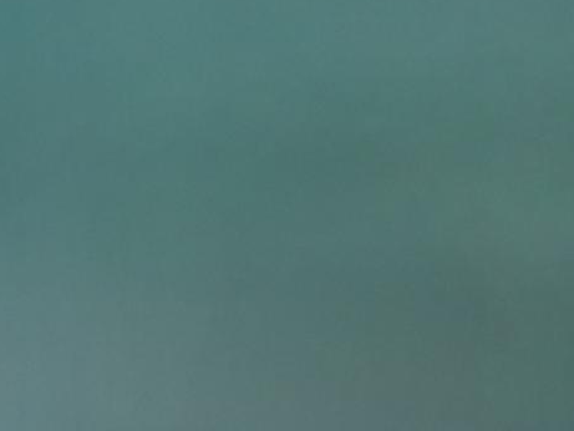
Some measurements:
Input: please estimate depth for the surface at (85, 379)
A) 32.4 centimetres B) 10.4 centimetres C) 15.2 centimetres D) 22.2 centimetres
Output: B) 10.4 centimetres
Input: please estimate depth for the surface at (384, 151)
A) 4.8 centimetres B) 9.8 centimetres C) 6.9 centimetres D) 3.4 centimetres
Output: B) 9.8 centimetres
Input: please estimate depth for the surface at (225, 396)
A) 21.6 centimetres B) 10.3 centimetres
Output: B) 10.3 centimetres
